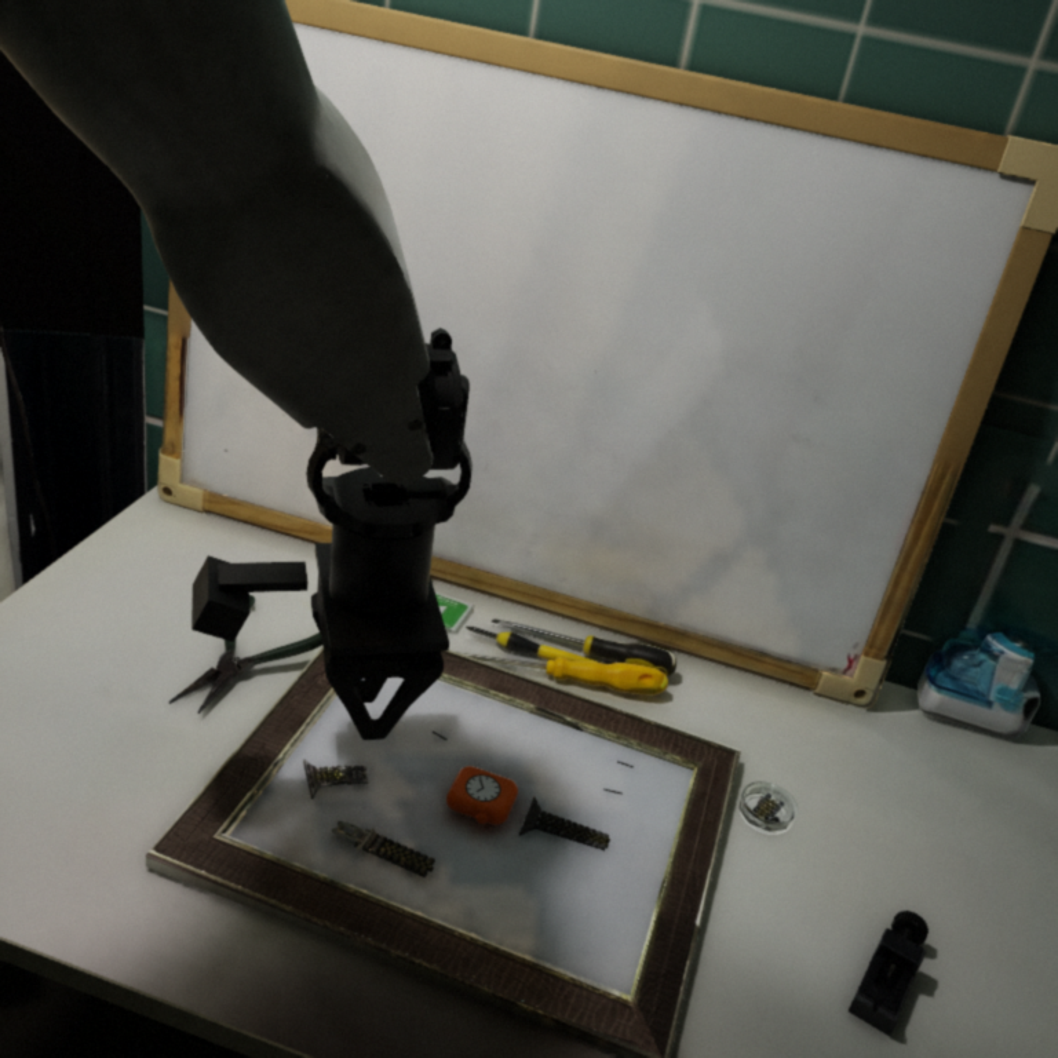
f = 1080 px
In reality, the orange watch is 40 millimeters wide.
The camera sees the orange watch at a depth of 682 millimeters.
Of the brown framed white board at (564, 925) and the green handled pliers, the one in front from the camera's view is the brown framed white board.
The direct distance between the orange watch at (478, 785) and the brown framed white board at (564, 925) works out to 105 millimeters.
